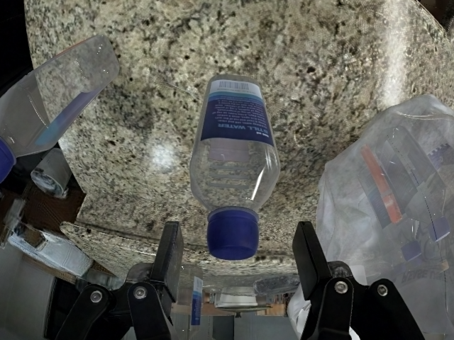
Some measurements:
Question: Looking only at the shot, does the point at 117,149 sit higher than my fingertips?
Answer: yes

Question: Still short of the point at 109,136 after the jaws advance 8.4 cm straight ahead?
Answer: yes

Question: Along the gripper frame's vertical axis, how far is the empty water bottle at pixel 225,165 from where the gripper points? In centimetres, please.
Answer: up by 2.7 cm

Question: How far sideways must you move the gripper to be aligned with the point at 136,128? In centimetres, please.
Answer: left by 13.5 cm

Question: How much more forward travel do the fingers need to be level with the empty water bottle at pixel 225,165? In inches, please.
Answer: 1.0 in

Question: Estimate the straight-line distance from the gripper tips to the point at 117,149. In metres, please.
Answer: 0.270 m

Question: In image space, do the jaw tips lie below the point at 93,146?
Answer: yes

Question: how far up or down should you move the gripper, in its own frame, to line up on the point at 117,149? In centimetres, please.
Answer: down by 3.2 cm

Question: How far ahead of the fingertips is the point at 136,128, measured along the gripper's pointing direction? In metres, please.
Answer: 0.180 m

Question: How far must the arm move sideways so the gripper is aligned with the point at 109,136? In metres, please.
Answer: left by 0.188 m

